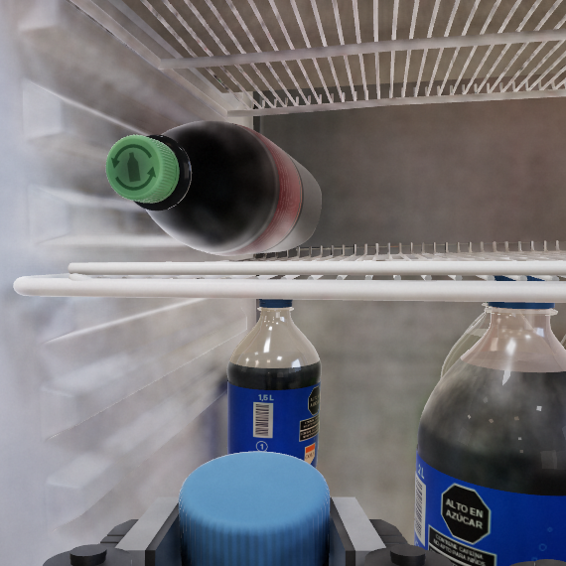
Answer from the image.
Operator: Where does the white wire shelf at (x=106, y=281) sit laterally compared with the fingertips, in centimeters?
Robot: From here, 6.0 cm left.
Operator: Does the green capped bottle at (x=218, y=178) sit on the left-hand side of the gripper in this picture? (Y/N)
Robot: Y
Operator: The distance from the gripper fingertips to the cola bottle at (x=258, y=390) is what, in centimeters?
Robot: Close to 36.6 cm.
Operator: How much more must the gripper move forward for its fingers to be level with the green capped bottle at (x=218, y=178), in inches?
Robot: Something like 6.8 in.
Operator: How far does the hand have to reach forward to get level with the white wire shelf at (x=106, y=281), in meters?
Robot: Still 0.098 m.
